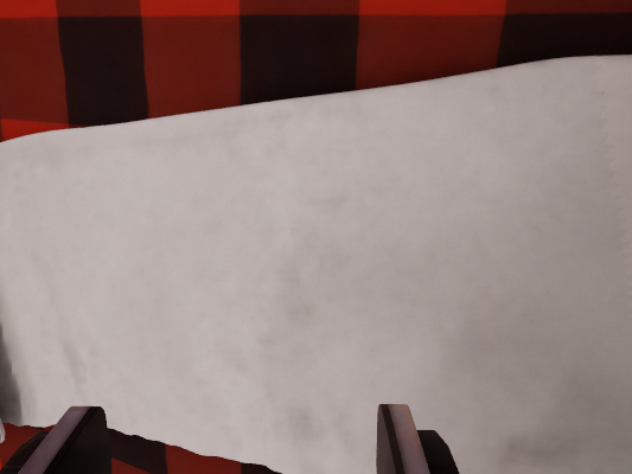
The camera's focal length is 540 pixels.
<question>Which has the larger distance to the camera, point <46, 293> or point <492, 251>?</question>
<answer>point <46, 293></answer>
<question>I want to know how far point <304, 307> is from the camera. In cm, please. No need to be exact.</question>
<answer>about 19 cm</answer>
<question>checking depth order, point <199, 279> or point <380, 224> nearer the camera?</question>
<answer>point <380, 224></answer>
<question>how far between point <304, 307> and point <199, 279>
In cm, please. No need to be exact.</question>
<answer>about 4 cm</answer>
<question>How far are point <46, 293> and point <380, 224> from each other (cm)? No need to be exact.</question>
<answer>about 16 cm</answer>
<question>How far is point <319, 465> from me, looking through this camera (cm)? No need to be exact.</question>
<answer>about 20 cm</answer>
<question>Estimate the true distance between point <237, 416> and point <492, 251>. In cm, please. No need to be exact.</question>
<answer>about 12 cm</answer>
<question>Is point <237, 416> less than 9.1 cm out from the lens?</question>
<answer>no</answer>
